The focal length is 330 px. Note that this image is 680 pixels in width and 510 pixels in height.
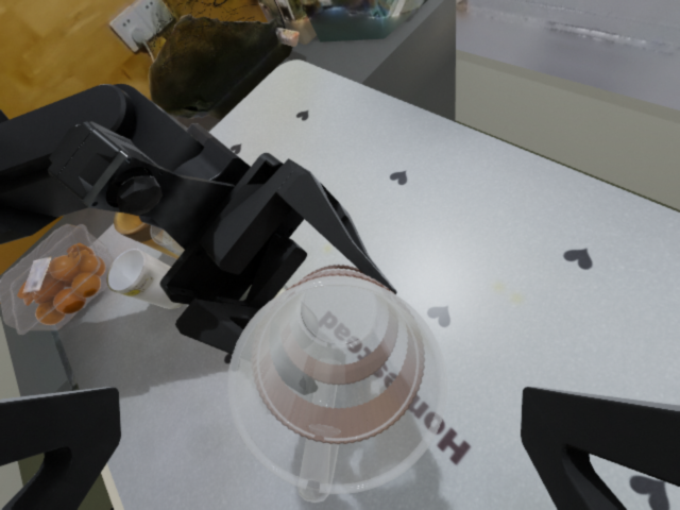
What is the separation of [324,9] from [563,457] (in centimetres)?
115.8

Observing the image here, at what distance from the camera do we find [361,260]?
0.541 ft

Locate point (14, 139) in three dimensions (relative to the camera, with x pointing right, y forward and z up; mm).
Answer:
(-241, 240, 85)

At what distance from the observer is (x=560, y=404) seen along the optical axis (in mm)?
66

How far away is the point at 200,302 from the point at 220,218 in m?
0.05

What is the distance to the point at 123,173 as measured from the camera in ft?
0.42

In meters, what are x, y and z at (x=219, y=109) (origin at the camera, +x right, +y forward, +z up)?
(-0.375, 1.011, 0.451)

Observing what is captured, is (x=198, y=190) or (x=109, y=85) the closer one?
(x=198, y=190)

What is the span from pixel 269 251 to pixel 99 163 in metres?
0.11

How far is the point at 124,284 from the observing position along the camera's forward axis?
0.46 m

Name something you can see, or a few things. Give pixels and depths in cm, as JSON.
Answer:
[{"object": "clear mug", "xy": [347, 351], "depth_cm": 21.7}, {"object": "clear plastic fruit box", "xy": [55, 256], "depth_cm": 53.2}]

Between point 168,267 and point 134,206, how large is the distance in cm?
39.2

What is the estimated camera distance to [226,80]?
973 millimetres

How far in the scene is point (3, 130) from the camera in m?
0.24

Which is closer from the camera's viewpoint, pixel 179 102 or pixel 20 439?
pixel 20 439

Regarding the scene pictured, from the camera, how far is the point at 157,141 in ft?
0.74

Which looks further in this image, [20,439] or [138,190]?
[138,190]

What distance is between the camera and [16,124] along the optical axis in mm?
242
